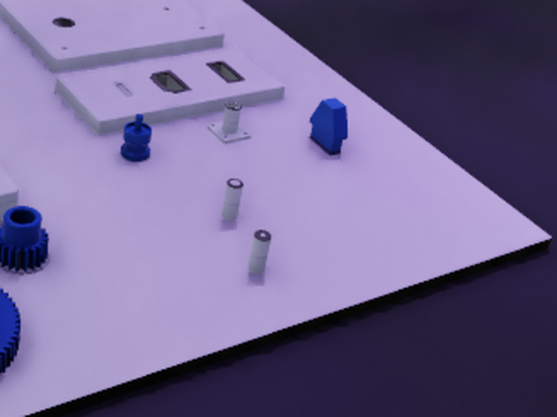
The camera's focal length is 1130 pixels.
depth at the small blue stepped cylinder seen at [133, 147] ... 0.546 m.
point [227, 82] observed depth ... 0.614 m.
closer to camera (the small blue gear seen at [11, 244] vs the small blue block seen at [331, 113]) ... The small blue gear.
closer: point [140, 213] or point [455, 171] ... Point [140, 213].
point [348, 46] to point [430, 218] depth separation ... 0.162 m.
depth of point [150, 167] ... 0.547 m.
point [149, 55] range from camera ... 0.639 m.
